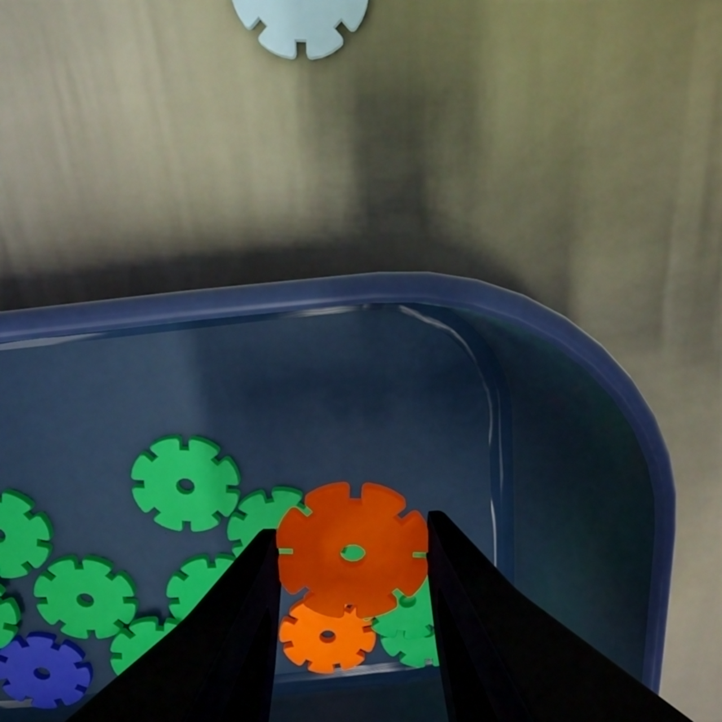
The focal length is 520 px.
* **EE vertical move in image to aim at the blue block at (19, 664):** down
* **end effector approach offset of the green notched disc at (164, 498) (m):** 0.045
* **required lateral move for the blue block at (19, 664):** left
* **required lateral move for the green notched disc at (164, 498):** left
